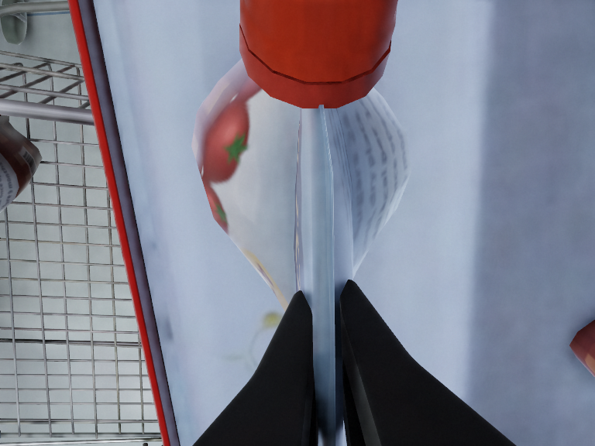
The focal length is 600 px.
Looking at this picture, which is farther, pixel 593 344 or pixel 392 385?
pixel 593 344

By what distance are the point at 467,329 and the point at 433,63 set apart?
0.472 feet

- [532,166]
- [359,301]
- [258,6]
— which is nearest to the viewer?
[258,6]

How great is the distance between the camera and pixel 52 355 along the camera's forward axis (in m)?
1.24

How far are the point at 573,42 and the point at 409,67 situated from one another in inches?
2.98

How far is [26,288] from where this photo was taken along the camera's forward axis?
3.853 feet

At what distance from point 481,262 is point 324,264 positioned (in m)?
0.25

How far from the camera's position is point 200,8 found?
23.8 cm

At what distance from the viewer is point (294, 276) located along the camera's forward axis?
13.9 centimetres

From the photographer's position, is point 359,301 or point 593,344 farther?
point 593,344

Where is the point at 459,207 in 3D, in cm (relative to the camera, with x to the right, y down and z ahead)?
(7.9, -0.7, 29.1)

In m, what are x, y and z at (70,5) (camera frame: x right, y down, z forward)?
(-0.080, -0.077, 0.213)

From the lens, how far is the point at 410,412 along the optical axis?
0.220 ft

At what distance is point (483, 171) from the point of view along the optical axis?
0.29 metres

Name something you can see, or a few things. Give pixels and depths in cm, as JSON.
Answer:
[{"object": "wire shopping cart", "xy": [71, 116], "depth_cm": 31.5}]

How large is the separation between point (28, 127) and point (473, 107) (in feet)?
1.48

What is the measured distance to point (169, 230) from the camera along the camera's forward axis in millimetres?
273

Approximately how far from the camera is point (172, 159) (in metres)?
0.26
